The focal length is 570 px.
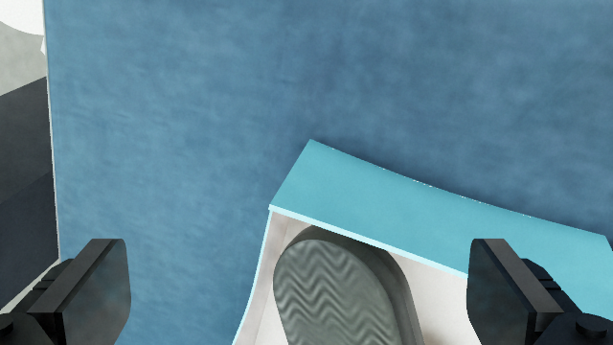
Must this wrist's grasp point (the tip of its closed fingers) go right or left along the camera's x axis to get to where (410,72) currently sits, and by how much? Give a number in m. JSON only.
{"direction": "right", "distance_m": 0.065}

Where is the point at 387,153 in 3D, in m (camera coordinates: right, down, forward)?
(0.053, -0.012, 0.373)

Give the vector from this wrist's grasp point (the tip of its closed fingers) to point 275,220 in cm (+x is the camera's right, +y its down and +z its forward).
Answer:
(-1.5, 0.4, 17.2)

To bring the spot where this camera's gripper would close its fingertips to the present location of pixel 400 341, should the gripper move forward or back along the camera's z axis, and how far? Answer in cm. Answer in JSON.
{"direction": "forward", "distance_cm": 16.8}

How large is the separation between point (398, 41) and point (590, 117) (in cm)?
11.9

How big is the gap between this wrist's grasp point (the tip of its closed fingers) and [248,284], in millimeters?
314

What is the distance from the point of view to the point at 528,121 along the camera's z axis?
341 millimetres

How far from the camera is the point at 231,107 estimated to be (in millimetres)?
389

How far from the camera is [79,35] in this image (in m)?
0.395

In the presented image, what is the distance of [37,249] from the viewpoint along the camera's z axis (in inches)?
24.74

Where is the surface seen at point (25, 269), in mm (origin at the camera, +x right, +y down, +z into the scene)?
(-305, 106, 619)

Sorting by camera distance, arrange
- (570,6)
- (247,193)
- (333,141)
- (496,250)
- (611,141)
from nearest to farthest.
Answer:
(496,250) < (570,6) < (611,141) < (333,141) < (247,193)

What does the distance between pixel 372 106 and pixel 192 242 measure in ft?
0.606

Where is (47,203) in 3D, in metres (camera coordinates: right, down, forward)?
(-0.278, 0.033, 0.612)

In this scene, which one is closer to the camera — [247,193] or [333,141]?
[333,141]

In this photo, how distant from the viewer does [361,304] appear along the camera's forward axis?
0.318 metres

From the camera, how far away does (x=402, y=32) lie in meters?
0.337

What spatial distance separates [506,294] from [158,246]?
1.250ft

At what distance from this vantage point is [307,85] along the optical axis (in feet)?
1.205

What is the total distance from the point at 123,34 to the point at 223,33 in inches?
2.90

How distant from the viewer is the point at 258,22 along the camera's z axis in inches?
14.09

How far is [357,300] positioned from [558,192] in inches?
5.76

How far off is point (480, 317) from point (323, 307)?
0.680 ft

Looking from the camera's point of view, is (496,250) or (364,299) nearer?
(496,250)

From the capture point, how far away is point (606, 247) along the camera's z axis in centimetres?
34.6

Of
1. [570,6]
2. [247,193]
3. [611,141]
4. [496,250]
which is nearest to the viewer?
[496,250]

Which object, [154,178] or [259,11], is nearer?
[259,11]
